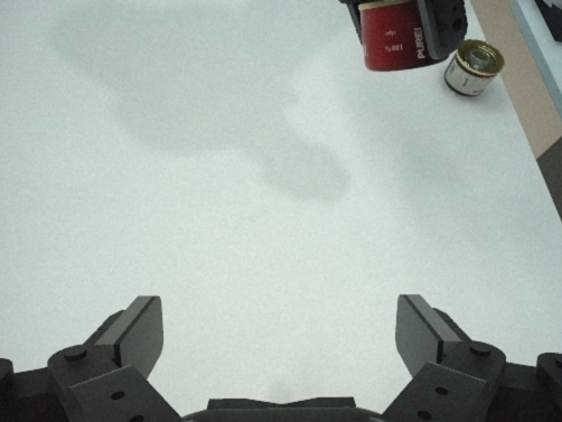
20 cm: is the food can at pixel <465, 74> farther than that from the camera? (Y/N) Y
Figure out whether pixel <480, 359> or pixel <353, 118> is nearer the camera. Pixel <480, 359>
Where along the depth axis is pixel <511, 170>, counting from the camera? [cm] About 40.3 cm
Please give distance of pixel <211, 392> from the food can at pixel <465, 74>. [cm] About 39.5 cm
Find the distance between pixel <166, 309> and pixel <511, 170>. [cm] About 35.7 cm
If I'm looking through this camera, how far away is pixel <211, 392>? [cm] About 27.9 cm
pixel <166, 309> vs pixel <84, 8>, which is further away Pixel <84, 8>
